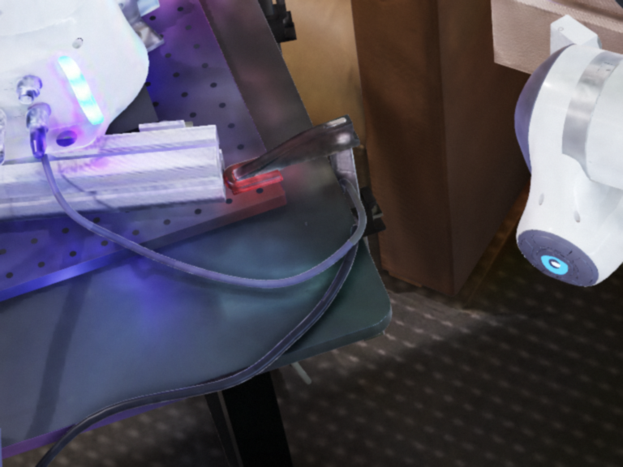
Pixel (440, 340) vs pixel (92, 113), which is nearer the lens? Of pixel (440, 340) and pixel (92, 113), the one in front from the camera's view is pixel (92, 113).
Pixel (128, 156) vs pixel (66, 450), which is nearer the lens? Of pixel (128, 156) and pixel (66, 450), the one in front from the camera's view is pixel (128, 156).
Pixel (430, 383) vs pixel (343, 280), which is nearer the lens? Of pixel (430, 383) and pixel (343, 280), the one in front from the camera's view is pixel (343, 280).
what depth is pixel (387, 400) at In camera coordinates, pixel (387, 400) has a depth of 2.0 m.
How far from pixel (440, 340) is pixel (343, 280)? Pixel (343, 280) and pixel (440, 340) are 0.9 m apart.
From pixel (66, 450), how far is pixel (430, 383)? Measured in 3D, the distance from pixel (66, 450) to pixel (430, 383) is 0.5 m.
